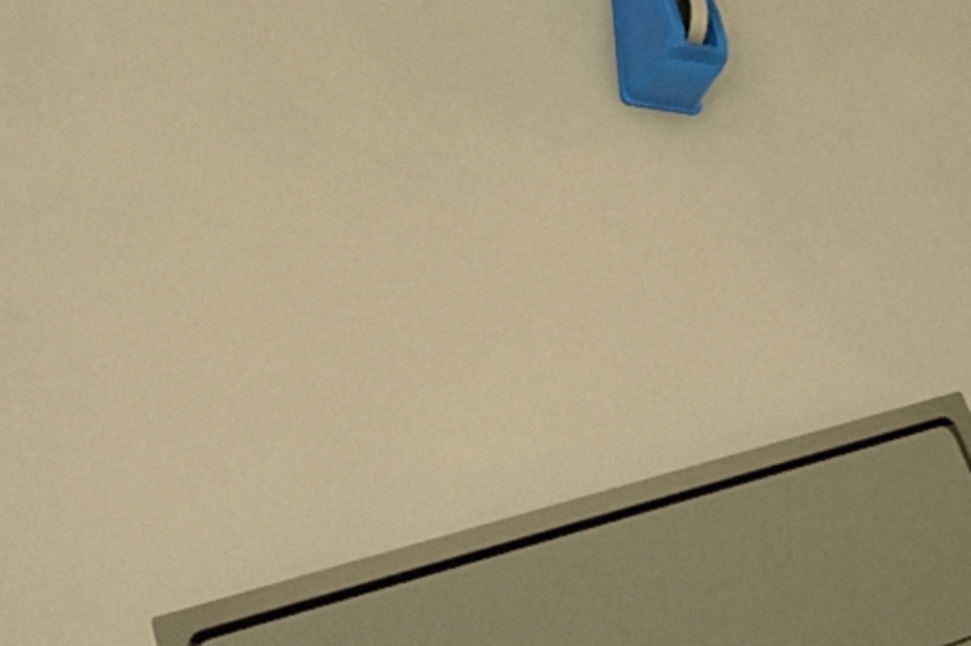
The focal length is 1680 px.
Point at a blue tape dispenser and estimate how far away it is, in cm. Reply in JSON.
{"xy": [667, 53], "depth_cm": 97.4}
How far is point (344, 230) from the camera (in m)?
0.908
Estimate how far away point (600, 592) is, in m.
0.861
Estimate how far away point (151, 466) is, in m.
0.816
